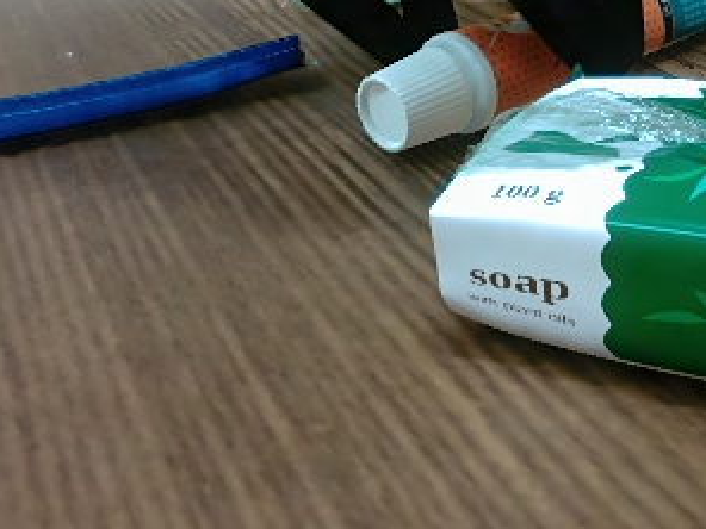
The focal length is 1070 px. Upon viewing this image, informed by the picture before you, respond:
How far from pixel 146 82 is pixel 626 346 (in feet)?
0.504

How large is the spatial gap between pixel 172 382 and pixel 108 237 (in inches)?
2.18

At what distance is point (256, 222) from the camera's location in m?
0.204

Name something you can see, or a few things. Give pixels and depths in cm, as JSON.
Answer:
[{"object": "blue razor", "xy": [60, 117], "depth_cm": 25.3}]

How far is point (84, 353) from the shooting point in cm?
17.2

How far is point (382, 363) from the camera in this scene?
0.157 m

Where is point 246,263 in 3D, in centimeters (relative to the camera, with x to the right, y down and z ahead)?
(-1.8, 0.0, 19.1)

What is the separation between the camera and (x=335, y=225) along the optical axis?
0.652ft

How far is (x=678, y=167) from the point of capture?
13.6cm

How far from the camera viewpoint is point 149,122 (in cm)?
26.0

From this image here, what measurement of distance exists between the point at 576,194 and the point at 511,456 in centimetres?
3.5

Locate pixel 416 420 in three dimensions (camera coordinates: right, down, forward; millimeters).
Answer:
(9, 21, 144)

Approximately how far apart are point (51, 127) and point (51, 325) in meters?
0.084

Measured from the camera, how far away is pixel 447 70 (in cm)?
21.3

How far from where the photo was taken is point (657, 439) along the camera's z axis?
13.2cm
